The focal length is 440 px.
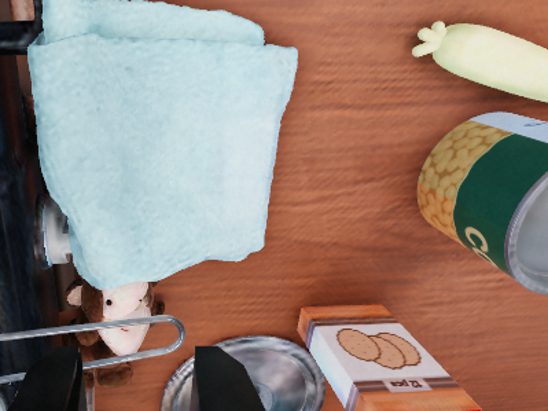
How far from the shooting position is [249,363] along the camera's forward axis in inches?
10.34

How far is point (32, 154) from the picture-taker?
15.9 centimetres

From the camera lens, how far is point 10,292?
14.9 centimetres

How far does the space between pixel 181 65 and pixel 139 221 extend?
0.066m

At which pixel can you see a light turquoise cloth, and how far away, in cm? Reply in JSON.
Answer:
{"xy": [151, 147], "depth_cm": 17.0}

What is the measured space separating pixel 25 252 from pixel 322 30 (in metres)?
0.155

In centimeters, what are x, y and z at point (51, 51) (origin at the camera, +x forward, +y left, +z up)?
(12.0, 7.0, 4.8)

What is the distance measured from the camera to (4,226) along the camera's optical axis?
138 mm

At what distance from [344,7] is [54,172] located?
0.458ft

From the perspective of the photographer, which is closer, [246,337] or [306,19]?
[306,19]

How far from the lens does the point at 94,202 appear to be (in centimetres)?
15.0

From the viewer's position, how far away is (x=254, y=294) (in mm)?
245

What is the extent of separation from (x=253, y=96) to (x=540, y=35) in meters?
0.138

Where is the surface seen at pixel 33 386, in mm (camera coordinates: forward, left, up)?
(86, 53, -40)

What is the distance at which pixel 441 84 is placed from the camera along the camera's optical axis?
9.12 inches

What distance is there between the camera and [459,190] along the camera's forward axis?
0.743ft
